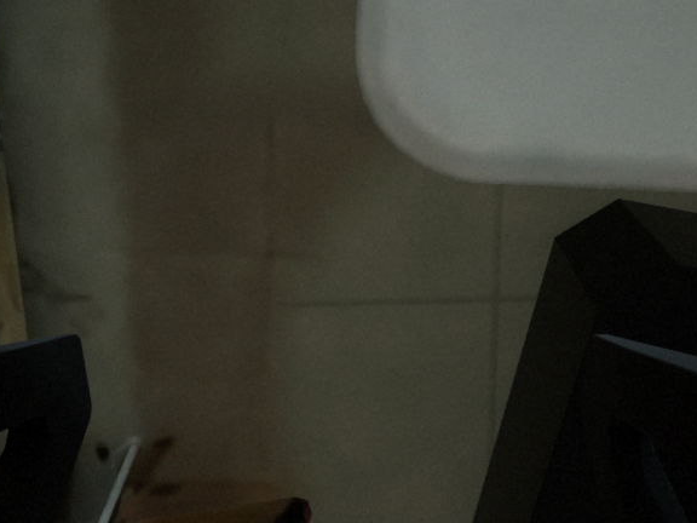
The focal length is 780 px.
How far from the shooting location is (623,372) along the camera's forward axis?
10.0 centimetres

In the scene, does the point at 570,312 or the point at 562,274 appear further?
the point at 562,274

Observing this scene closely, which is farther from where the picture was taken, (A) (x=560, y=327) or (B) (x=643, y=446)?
(A) (x=560, y=327)

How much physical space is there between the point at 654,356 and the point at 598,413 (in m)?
0.02

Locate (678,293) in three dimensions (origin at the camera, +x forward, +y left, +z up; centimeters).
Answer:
(72.9, -31.6, -3.1)

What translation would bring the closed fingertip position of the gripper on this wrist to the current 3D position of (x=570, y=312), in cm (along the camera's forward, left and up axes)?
(70.2, -24.0, -3.8)

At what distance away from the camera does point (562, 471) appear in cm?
81.2

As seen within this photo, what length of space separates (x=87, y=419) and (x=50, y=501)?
16 millimetres

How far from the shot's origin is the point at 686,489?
2.674 ft

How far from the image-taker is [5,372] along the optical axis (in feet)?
0.33

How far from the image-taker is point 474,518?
1.09 metres

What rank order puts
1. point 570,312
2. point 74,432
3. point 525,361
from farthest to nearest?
point 525,361 > point 570,312 > point 74,432

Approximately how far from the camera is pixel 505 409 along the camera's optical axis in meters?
1.03

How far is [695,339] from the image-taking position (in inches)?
29.42

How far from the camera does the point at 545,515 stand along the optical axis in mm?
835

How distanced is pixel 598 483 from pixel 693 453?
35mm

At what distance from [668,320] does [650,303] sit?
0.089 feet

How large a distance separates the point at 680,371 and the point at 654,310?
0.70m

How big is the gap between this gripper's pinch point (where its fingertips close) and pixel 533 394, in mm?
832

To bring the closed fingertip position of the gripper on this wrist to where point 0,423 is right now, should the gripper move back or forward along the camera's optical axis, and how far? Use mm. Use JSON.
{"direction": "back", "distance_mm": 24}

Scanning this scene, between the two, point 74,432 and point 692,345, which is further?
point 692,345

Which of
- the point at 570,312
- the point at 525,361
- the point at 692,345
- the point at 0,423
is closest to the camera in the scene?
the point at 0,423

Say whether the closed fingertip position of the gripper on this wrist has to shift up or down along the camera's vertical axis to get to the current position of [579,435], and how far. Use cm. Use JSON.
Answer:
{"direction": "down", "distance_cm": 16.2}

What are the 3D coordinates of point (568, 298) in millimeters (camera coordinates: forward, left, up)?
(841, -241, -40)

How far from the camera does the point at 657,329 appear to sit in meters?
0.74

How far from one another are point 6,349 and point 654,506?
86 mm

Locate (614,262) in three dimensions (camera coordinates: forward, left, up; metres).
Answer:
(0.799, -0.277, -0.001)
